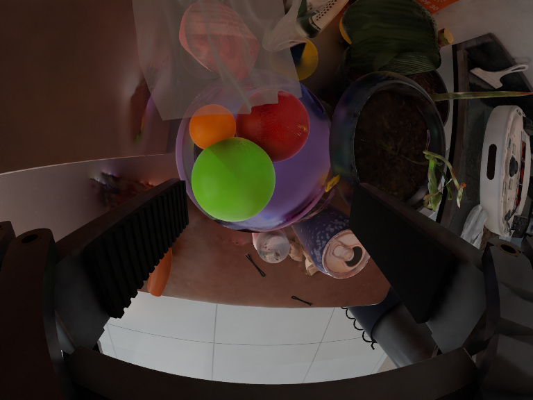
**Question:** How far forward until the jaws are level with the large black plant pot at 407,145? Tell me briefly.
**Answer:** 14.7 cm in the pointing direction.

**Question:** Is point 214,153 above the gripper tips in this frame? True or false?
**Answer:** True.

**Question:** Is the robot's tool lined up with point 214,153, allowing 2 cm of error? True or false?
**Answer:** False.

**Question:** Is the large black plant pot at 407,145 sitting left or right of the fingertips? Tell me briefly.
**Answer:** right

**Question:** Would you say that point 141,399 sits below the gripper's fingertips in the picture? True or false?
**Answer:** True.

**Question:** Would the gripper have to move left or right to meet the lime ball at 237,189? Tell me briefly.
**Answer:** Confirmed: left.

